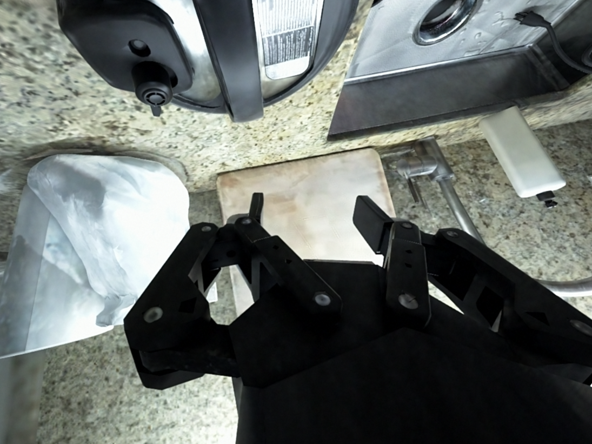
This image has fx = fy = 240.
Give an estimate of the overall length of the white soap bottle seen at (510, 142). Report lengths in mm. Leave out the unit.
177
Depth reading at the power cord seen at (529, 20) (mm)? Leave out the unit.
458
